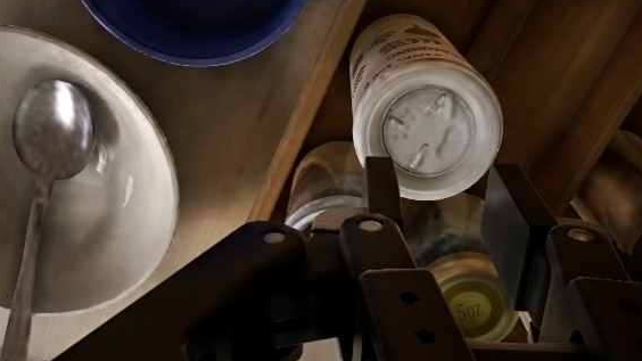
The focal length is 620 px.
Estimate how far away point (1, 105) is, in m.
0.312
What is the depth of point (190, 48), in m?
0.278
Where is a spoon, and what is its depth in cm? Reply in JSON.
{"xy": [43, 114], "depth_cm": 31.0}
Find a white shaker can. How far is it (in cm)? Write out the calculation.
Location: (454, 147)
Endpoints: (358, 159), (467, 61)
Span in the image = √((467 − 358)² + (159 − 61)²) = 147 px
Real span ≈ 4.7 cm
Depth = focal length × real span / span in the image = 620 × 4.7 / 147 = 19.8 cm
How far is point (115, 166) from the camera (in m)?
0.328
